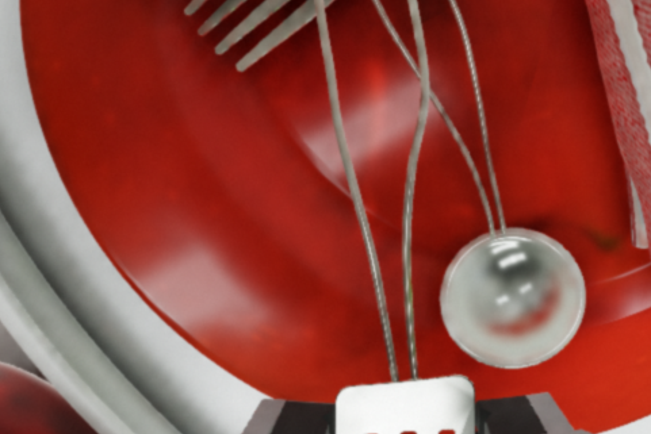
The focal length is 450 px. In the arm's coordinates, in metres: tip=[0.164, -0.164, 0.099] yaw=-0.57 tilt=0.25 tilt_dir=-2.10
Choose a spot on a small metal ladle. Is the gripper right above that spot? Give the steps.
Small metal ladle: at (533, 299)
Going straight down, the gripper lands at: (403, 358)
Gap right in the image ≈ 0.033 m
Gap up in the image ≈ 0.011 m
Image right, in the arm's axes = (cos(yaw), sin(yaw)) = (cos(-0.57), sin(-0.57)) = (0.842, -0.540)
Image up, in the arm's axes = (-sin(yaw), cos(yaw)) = (0.540, 0.842)
Move = gap right × image right + gap up × image up = 0.033 × (0.842, -0.540) + 0.011 × (0.540, 0.842) = (0.034, -0.009) m
Goal = tip + move = (0.164, -0.164) + (0.034, -0.009) = (0.198, -0.173) m
Distance to move = √(0.034² + (-0.009)²) = 0.035 m
Lined up (within 0.02 m)? 0.035 ≥ 0.02, so no
